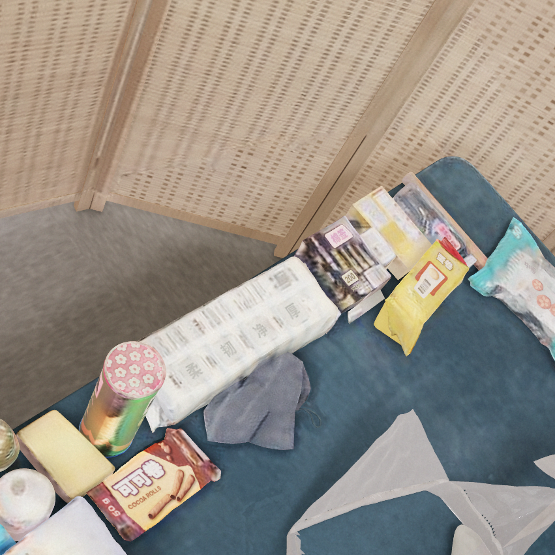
gripper opening for the yellow snack bag at x=417, y=287 ... 7 cm.
distance camera to the grey-blue cloth ... 147 cm.
viewer distance to the yellow sponge ... 132 cm.
